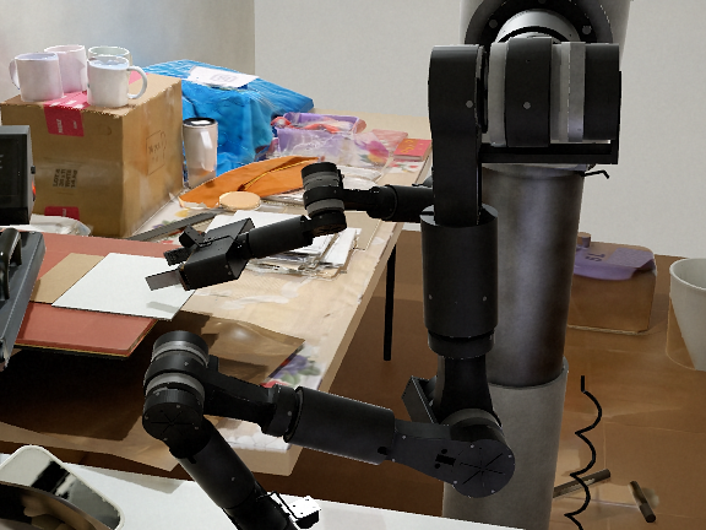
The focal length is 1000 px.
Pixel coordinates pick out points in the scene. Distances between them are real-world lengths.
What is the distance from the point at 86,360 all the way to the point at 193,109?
3.274 feet

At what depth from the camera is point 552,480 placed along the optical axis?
1579 millimetres

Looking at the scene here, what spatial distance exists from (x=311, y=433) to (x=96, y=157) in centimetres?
120.5

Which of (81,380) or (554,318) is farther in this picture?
(81,380)

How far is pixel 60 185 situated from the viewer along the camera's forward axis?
2.09 m

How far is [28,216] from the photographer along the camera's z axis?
158.6 centimetres

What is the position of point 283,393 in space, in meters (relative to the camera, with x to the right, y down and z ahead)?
(-0.069, 0.129, 1.009)

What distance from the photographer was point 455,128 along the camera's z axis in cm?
97.4

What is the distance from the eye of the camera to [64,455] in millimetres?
2630

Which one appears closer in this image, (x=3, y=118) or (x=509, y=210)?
(x=509, y=210)

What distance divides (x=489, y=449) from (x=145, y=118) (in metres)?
1.30

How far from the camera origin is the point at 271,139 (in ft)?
8.63

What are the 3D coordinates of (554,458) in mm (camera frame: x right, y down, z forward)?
(317, 303, 1561)

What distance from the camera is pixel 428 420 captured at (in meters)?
1.11

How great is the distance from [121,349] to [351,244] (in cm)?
71.3

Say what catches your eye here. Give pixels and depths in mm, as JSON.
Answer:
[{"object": "white mug", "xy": [110, 77], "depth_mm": 2011}]

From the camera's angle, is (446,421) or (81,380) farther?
(81,380)

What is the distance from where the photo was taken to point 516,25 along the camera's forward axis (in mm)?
1073
